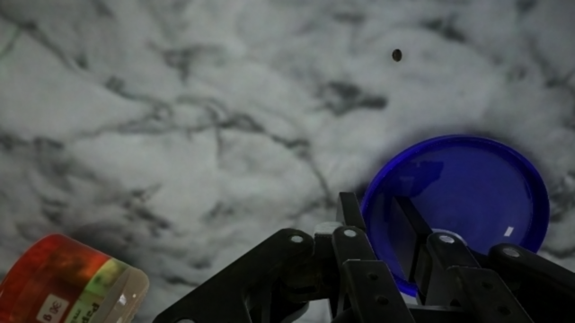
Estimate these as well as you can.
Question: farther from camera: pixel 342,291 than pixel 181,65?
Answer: no

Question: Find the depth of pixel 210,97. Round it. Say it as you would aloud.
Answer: sixteen centimetres

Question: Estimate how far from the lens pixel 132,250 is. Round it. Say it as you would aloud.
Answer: nineteen centimetres

